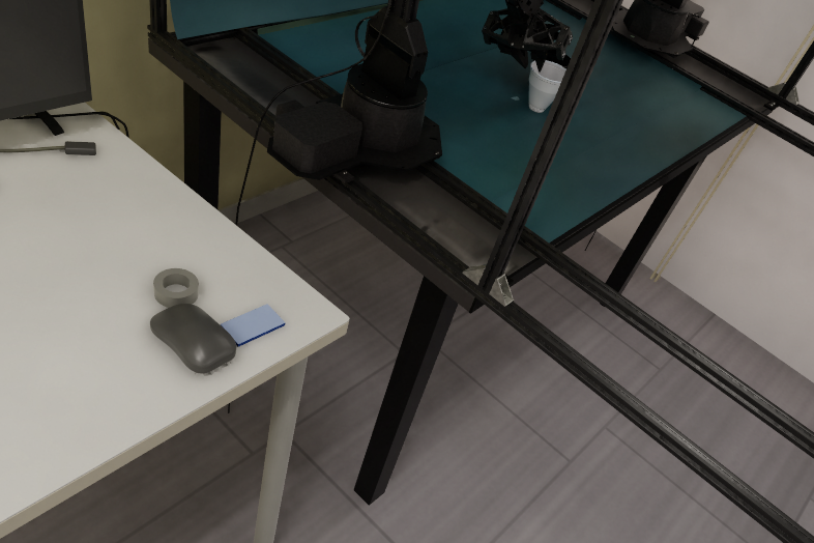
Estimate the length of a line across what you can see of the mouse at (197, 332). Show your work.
Physical size: about 5.8 cm
Edges: (176, 354), (212, 318)
Apparent size = sqrt((212 - 176)^2 + (354 - 318)^2) = 51 px
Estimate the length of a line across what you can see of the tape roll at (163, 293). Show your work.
Physical size: about 5.2 cm
Edges: (153, 288), (198, 288)
Apparent size = 198 - 153 = 45 px
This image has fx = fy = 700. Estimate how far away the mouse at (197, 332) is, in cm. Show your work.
Depth = focal length * physical size / apparent size = 700 * 5.8 / 51 = 79.6 cm
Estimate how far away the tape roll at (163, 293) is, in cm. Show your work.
Depth = focal length * physical size / apparent size = 700 * 5.2 / 45 = 80.9 cm
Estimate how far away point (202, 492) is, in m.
1.465
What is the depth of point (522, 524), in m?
1.592
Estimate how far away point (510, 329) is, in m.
2.019
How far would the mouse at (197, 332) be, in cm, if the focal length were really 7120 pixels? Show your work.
Depth = focal length * physical size / apparent size = 7120 * 5.8 / 51 = 809.7 cm
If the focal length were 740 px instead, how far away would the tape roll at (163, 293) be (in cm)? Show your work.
Depth = focal length * physical size / apparent size = 740 * 5.2 / 45 = 85.5 cm
